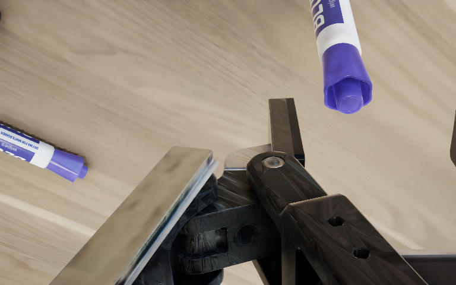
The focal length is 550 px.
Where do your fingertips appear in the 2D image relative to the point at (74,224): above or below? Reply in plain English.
The fingertips appear above the point at (74,224) in the 2D image.
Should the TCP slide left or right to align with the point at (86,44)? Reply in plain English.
That's left.
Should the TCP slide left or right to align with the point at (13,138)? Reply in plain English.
That's left.
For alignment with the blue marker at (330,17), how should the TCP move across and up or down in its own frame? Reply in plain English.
Move 0.3cm to the left and 1.2cm up.
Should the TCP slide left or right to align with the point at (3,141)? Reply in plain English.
That's left.
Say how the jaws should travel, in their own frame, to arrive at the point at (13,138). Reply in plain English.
Measured from the fingertips in the tool frame, the point at (13,138) lies 20.0cm to the left, 10.0cm down and 18.3cm forward.
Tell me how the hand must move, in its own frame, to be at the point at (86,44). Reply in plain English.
Move the gripper 13.7cm to the left, 2.9cm down and 17.1cm forward.
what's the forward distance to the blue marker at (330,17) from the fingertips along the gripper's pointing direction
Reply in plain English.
Something like 8.0cm.
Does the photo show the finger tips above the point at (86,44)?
No.
